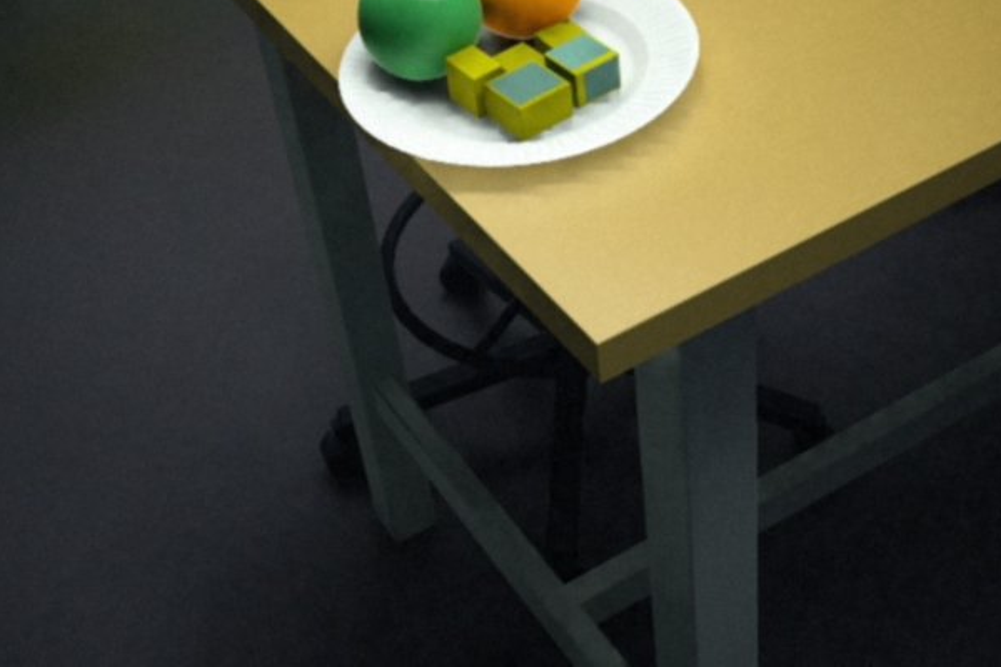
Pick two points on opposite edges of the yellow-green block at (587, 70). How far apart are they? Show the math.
True size ≈ 4.0 cm
Endpoints: (571, 40), (601, 96)
Size in pixels = √((601 - 571)² + (96 - 40)²) = 64 px
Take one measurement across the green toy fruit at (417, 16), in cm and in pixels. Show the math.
True size ≈ 7.7 cm
Endpoints: (357, 16), (482, 16)
Size in pixels = 482 - 357 = 125 px
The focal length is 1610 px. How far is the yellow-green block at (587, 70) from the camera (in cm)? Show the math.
Distance = focal length · true size / size in pixels = 1610 · 4.0 / 64 = 100.6 cm
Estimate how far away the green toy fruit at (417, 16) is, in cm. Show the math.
Distance = focal length · true size / size in pixels = 1610 · 7.7 / 125 = 99.2 cm
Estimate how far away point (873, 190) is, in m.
0.90
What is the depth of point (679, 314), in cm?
85.2
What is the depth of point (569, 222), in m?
0.91
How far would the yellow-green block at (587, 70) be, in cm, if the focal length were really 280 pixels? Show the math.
Distance = focal length · true size / size in pixels = 280 · 4.0 / 64 = 17.5 cm
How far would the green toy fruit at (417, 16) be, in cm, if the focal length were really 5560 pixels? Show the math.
Distance = focal length · true size / size in pixels = 5560 · 7.7 / 125 = 342.5 cm
